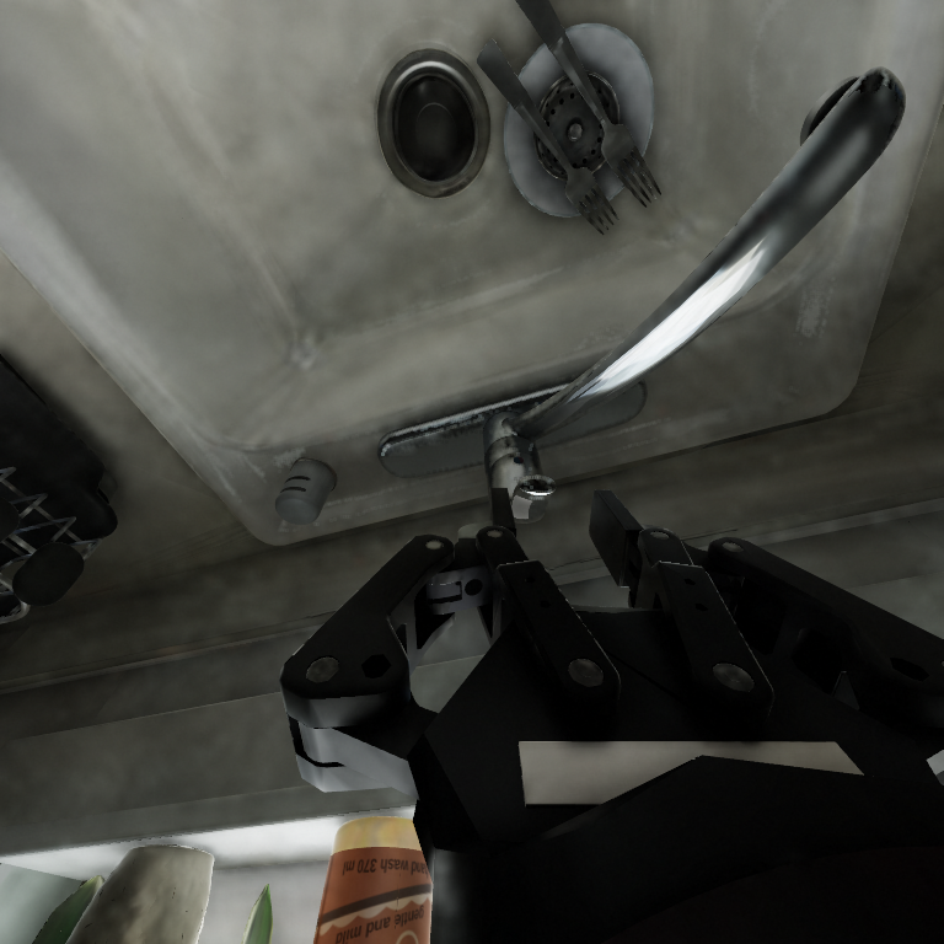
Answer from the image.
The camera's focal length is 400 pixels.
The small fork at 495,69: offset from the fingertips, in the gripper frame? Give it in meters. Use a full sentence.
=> It's 0.011 meters left, 0.284 meters up and 0.297 meters forward in the gripper's frame.
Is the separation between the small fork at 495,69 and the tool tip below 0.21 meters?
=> no
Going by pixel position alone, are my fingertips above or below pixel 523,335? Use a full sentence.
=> In the 2D image, the fingertips are below pixel 523,335.
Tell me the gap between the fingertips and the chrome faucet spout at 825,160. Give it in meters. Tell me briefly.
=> That's about 0.163 meters.
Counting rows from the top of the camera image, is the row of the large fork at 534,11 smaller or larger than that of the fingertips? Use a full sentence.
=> The row number is smaller for the large fork at 534,11.
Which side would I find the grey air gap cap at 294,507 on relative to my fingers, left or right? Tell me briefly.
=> I'd say left.
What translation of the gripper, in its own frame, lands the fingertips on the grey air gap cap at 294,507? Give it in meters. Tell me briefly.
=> Shift 0.193 meters left, 0.081 meters down and 0.178 meters forward.
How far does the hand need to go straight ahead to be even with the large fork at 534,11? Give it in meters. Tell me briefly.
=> About 0.285 meters along the axis.
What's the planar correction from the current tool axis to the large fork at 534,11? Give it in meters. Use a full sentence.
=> It's 0.019 meters right and 0.315 meters up in the gripper's frame.
